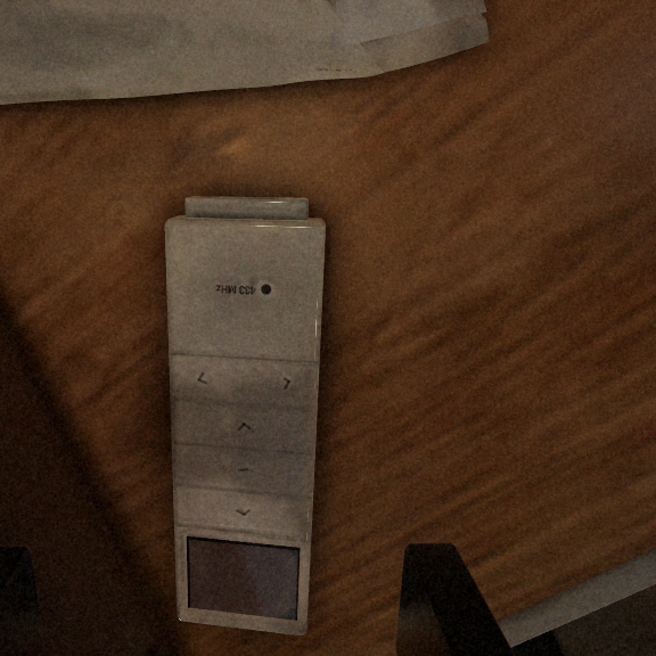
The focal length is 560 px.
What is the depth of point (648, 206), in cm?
14.4
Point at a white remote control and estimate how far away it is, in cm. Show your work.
Position in the image: (260, 575)
Opposite edges: (170, 414), (316, 416)
Apparent size = √((316 − 170)² + (416 − 414)²) = 146 px
Physical size ≈ 4.2 cm
Distance from the camera = focal length × physical size / apparent size = 560 × 4.2 / 146 = 16.1 cm
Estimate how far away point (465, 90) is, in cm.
14.3
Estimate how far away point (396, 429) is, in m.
0.170
